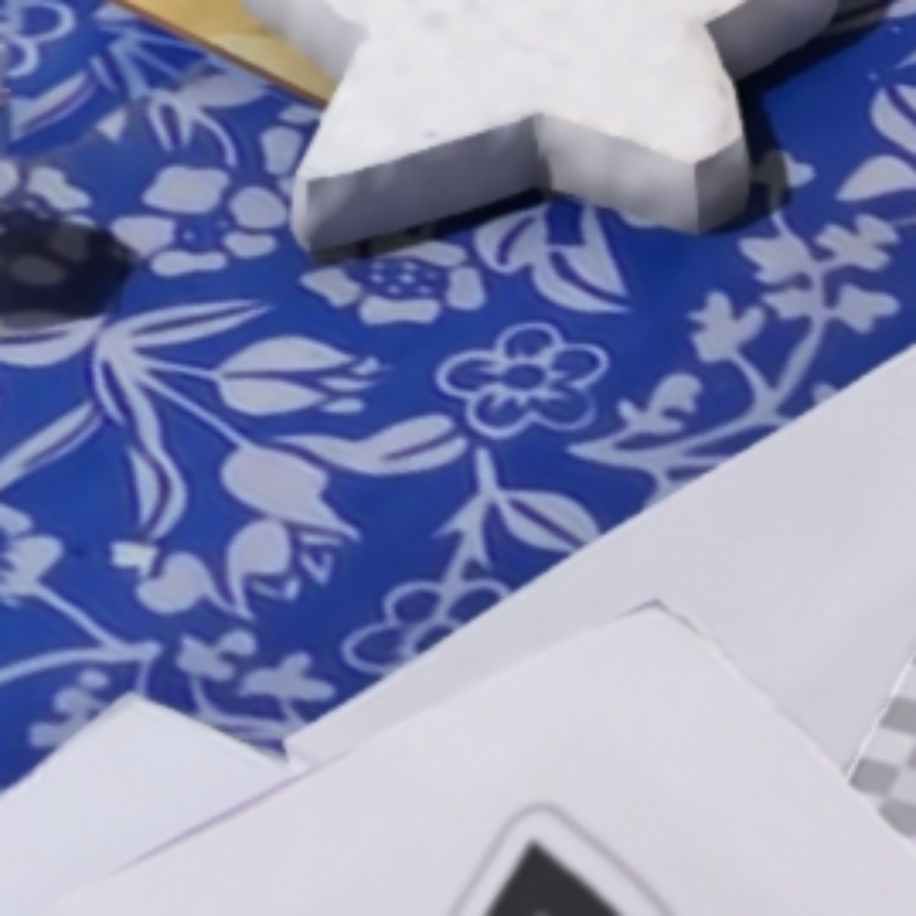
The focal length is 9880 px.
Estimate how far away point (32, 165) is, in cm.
128.4
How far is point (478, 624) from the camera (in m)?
1.203
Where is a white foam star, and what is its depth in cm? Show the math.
Position in the image: (539, 56)
Opposite edges: (286, 39), (830, 15)
Span in the image = √((830 − 286)² + (39 − 15)²) = 545 px
Actual span ≈ 7.1 cm
Distance from the camera = focal length × actual span ÷ span in the image = 9880 × 7.1 ÷ 545 = 128.7 cm
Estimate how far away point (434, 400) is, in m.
1.239
